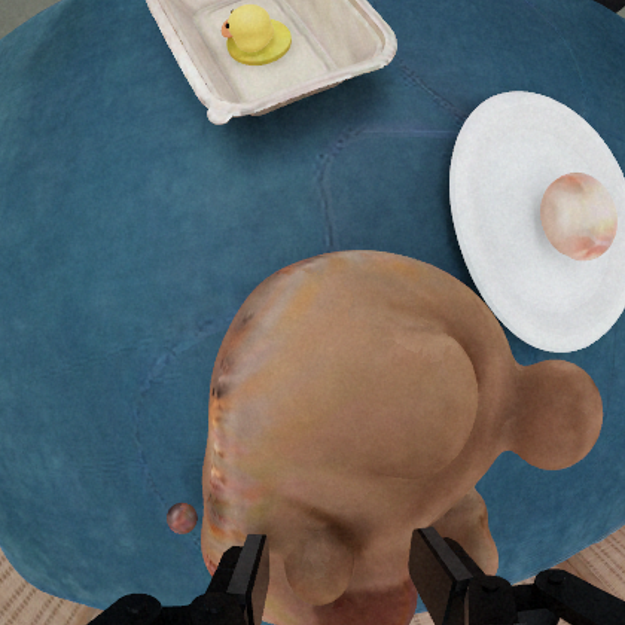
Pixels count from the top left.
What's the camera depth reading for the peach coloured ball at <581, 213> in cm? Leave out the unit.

16.5

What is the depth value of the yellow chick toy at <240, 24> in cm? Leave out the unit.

16.4

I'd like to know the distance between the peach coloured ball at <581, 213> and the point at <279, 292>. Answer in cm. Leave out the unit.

19.7

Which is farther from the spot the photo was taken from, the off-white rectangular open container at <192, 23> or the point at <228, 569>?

off-white rectangular open container at <192, 23>

